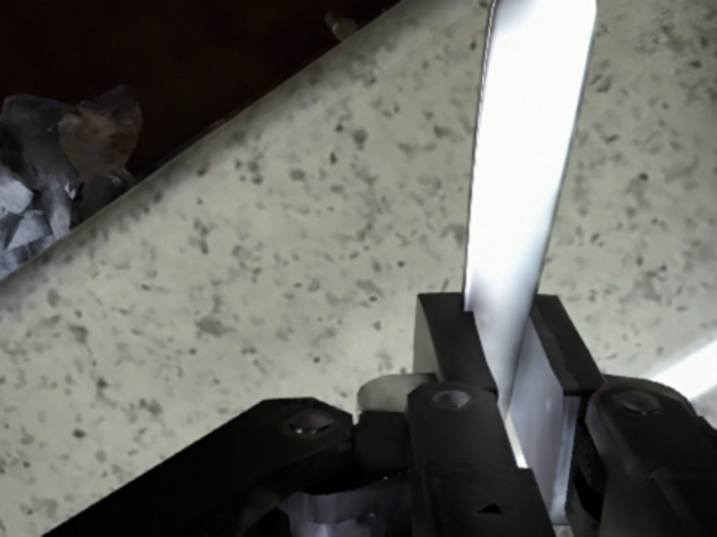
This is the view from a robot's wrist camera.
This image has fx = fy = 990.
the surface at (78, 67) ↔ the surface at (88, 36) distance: 3.8 cm
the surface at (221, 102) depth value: 113.9 cm
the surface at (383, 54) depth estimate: 29.1 cm
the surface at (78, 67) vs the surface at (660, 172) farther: The surface at (78, 67)
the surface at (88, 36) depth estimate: 111.3 cm
